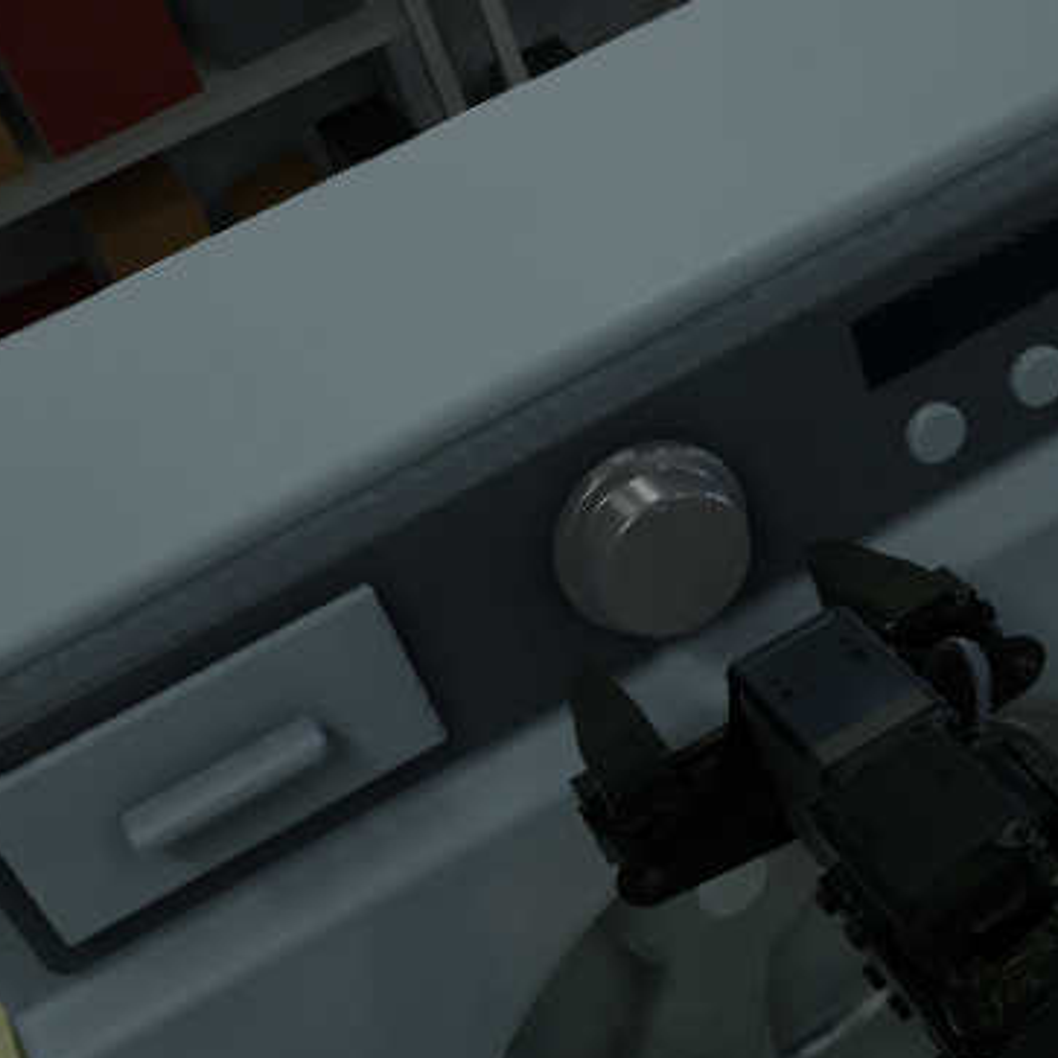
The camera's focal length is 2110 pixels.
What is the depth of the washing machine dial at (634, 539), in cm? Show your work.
Actual span ~ 4.6 cm
Edges: (553, 539), (749, 539)
Span in the image = 749 - 553 = 196 px
Depth = focal length * actual span / span in the image = 2110 * 4.6 / 196 = 49.5 cm
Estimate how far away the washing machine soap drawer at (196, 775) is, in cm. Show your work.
Actual span ~ 10.0 cm
Edges: (14, 873), (410, 662)
Span in the image = sqrt((410 - 14)**2 + (873 - 662)**2) = 449 px
Depth = focal length * actual span / span in the image = 2110 * 10.0 / 449 = 47.0 cm
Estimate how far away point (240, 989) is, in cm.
50.7
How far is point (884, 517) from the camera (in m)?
0.542
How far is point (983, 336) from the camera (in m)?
0.527
